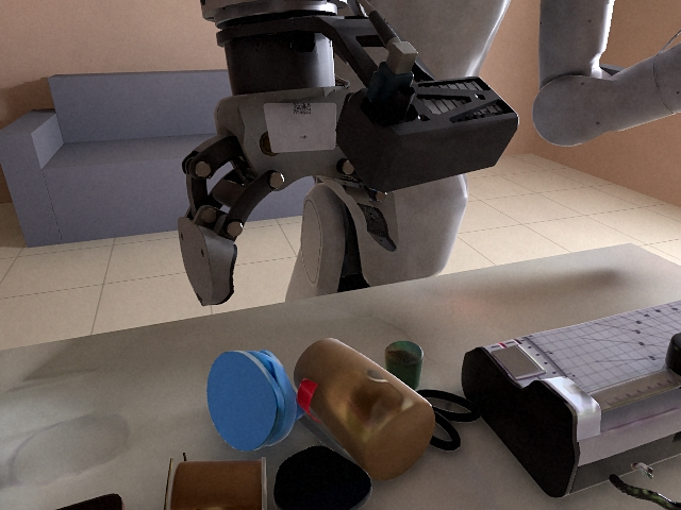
(1) Looking at this photo, what's the depth of the black cord at (636, 492)? Reply in plain English.
Solution: Looks like 31.3 cm.
(2) Looking at this photo, what's the depth of the blue disc at (264, 394)? Reply in plain English.
Solution: Looks like 36.7 cm.
(3) Looking at this photo, what's the depth of the red strip at (305, 389)? Reply in plain English.
Solution: Looks like 38.8 cm.
(4) Looking at this photo, what's the depth of the spot at pixel (289, 126)? Reply in plain English.
Solution: Looks like 25.1 cm.
(5) Looking at this photo, what's the depth of the spot at pixel (241, 201)? Reply in plain English.
Solution: Looks like 24.1 cm.
